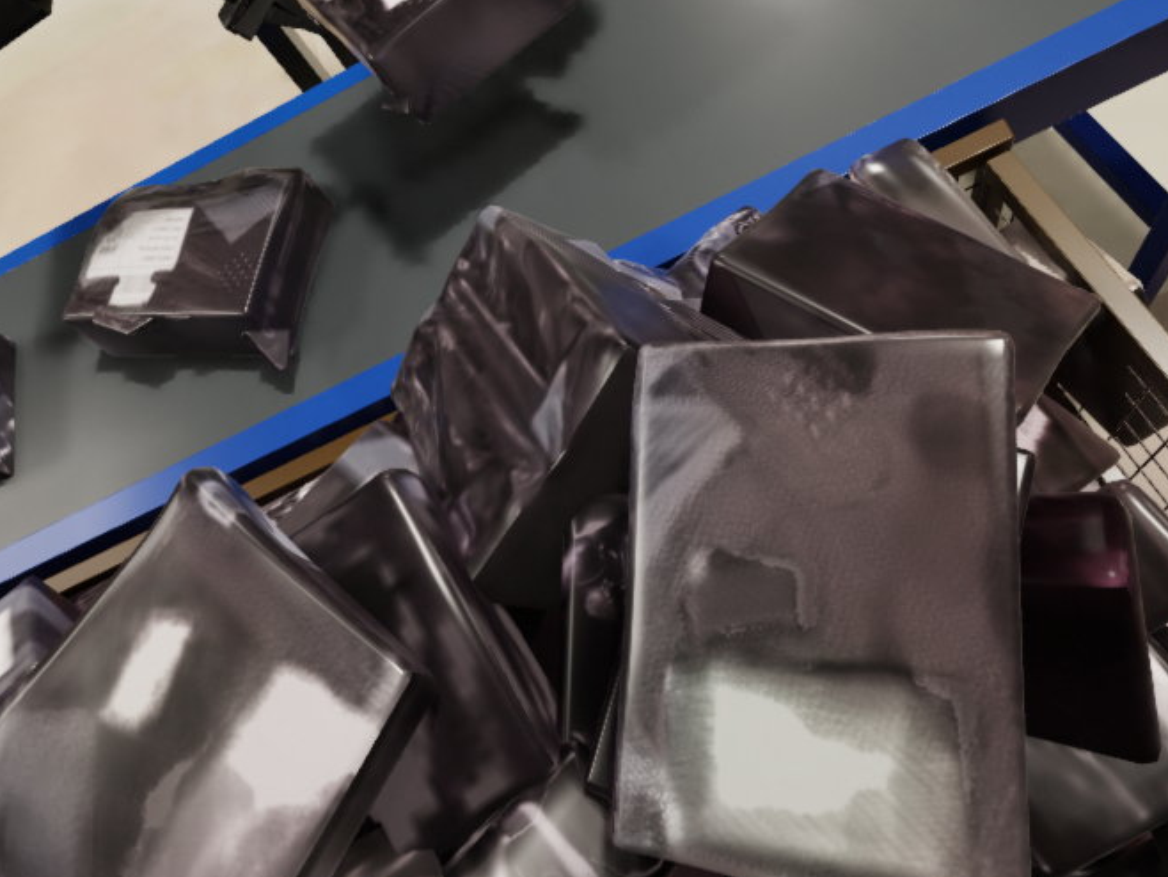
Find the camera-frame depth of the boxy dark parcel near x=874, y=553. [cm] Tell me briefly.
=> Roughly 44.2 centimeters from the viewpoint.
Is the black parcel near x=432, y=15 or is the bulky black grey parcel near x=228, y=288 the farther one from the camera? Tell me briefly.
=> It would be the bulky black grey parcel.
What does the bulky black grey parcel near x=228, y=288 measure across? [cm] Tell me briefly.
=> About 31.9 centimeters, judging by the image.
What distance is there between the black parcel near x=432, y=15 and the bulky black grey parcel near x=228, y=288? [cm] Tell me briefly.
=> About 42.2 centimeters apart.
